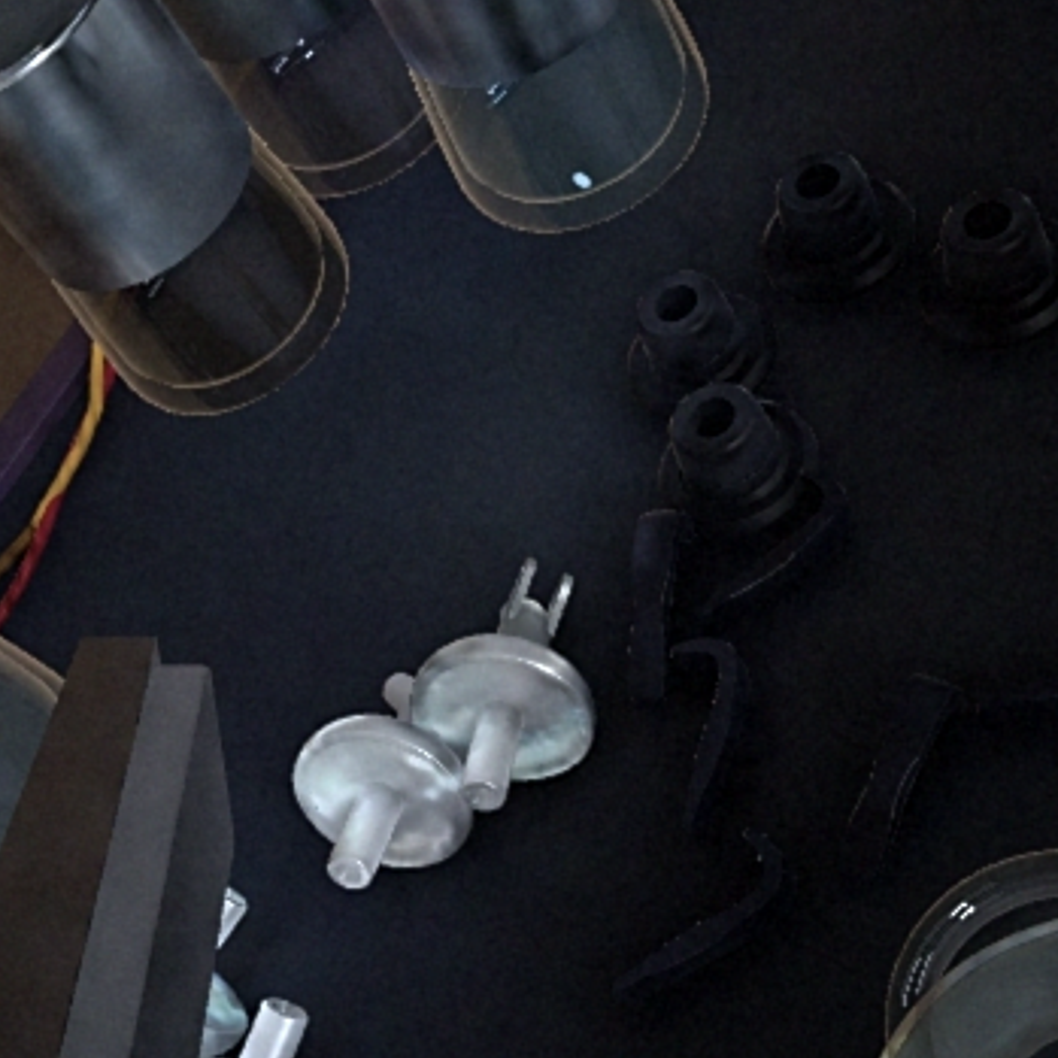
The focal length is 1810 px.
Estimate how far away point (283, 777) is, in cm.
37.4
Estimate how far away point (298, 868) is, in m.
0.361
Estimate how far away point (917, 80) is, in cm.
40.1
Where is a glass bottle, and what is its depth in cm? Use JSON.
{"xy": [586, 131], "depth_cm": 39.3}
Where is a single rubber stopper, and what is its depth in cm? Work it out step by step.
Pixel: (832, 234)
Endpoints: (801, 302), (864, 176)
Apparent size = √((864 - 801)² + (302 - 176)²) = 141 px
Actual size ≈ 2.9 cm
Depth = focal length × actual size / apparent size = 1810 × 2.9 / 141 = 37.2 cm
